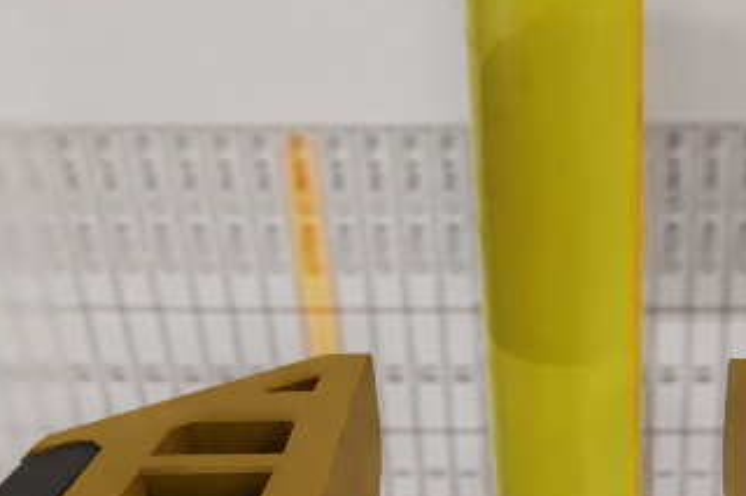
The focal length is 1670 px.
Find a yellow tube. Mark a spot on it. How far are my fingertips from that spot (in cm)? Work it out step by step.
Where the fingertips would meet: pixel (551, 413), depth ≈ 17.0 cm
Yellow tube: pixel (574, 12), depth ≈ 15.4 cm
Ahead = object depth − fingertip depth = 15.4 − 17.0 = -1.6 cm
Right of the fingertips ≈ 0.2 cm
Down from the fingertips ≈ -3.8 cm
Total distance = √(ahead² + right² + down²) = √((-1.6)² + 0.2² + (-3.8)²) = 4.1 cm
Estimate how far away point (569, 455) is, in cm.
18.5
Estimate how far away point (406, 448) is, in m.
0.19
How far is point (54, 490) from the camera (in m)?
0.13
